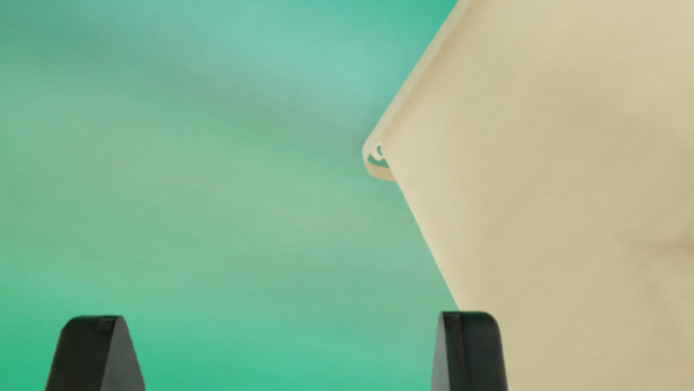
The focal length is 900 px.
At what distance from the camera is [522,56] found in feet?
0.662

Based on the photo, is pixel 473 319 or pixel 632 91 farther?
pixel 632 91

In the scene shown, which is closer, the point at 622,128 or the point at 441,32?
the point at 622,128

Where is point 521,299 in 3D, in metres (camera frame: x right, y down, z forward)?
(0.038, 0.022, 0.194)

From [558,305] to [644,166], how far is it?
3.4cm

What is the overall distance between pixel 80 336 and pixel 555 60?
125mm

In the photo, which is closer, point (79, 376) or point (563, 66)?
point (79, 376)

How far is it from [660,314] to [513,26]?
0.250 feet

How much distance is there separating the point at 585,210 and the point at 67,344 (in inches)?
4.44

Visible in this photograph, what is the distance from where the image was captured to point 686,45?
0.164m

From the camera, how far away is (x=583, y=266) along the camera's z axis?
0.590 feet

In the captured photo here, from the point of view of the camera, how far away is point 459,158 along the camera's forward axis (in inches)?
8.53

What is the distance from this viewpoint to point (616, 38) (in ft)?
0.586

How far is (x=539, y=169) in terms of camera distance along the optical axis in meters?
0.193

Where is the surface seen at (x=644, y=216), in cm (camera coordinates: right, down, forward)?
(5.6, 0.4, 16.9)

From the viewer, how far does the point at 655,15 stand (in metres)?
0.171

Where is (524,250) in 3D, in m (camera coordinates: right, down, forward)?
(0.038, 0.012, 0.195)

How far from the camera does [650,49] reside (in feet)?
0.561

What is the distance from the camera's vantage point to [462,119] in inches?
8.58

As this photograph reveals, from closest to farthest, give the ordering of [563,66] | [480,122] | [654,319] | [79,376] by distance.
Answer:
[79,376] < [654,319] < [563,66] < [480,122]

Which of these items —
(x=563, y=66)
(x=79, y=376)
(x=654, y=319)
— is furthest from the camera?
(x=563, y=66)

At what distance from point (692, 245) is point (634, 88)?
32 mm

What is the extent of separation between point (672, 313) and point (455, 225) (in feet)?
0.208
